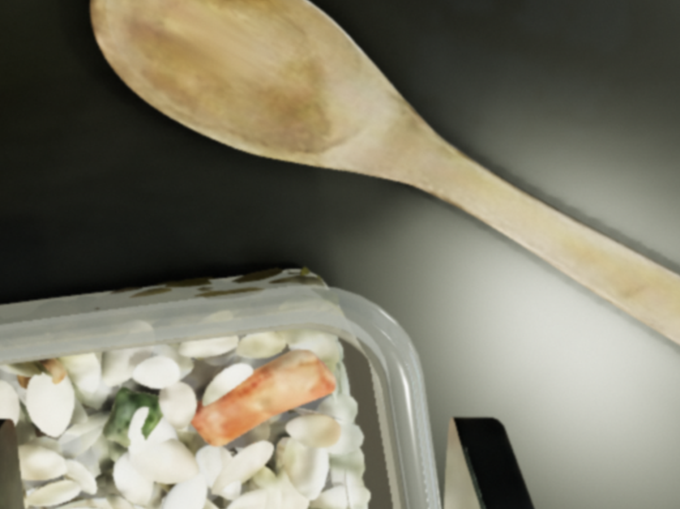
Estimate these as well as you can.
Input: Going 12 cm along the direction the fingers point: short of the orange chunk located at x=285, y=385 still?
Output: No
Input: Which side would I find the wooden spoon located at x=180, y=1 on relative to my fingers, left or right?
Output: left
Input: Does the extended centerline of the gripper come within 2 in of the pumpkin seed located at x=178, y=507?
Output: No
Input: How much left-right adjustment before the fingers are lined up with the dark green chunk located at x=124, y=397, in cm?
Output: left by 3.8
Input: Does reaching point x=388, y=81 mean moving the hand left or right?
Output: right
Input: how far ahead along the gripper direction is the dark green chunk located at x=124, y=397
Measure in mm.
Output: 82
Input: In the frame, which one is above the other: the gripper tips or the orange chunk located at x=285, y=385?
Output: The orange chunk located at x=285, y=385
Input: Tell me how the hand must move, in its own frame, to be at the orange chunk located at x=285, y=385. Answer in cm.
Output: right by 0.4, down by 3.7, forward by 7.9
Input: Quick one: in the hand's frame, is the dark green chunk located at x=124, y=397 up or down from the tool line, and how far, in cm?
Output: down by 4.3
